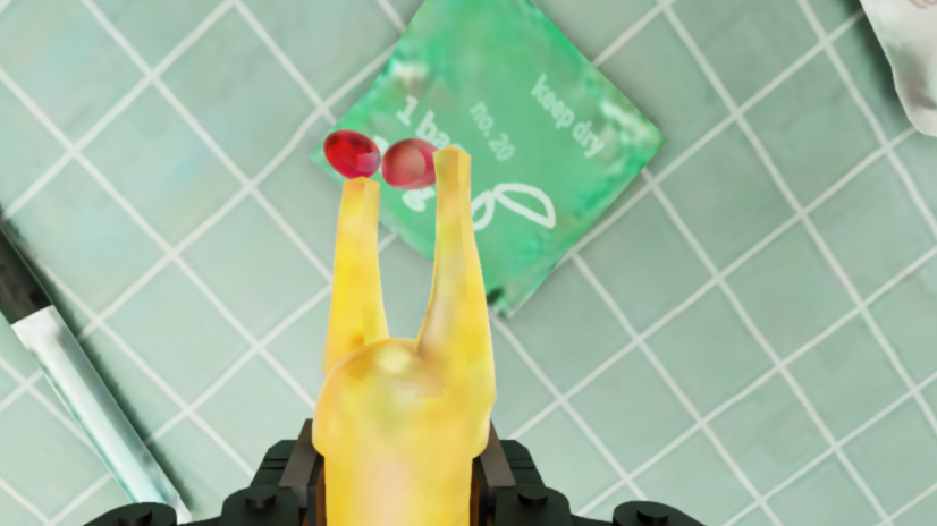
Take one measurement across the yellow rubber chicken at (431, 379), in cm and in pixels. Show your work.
Actual span ≈ 3.5 cm
Edge pixels: (323, 375), (495, 382)
Span in pixels = √((495 − 323)² + (382 − 375)²) = 172 px
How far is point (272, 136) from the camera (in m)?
0.247
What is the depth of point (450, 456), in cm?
12.9
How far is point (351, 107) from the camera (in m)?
0.246
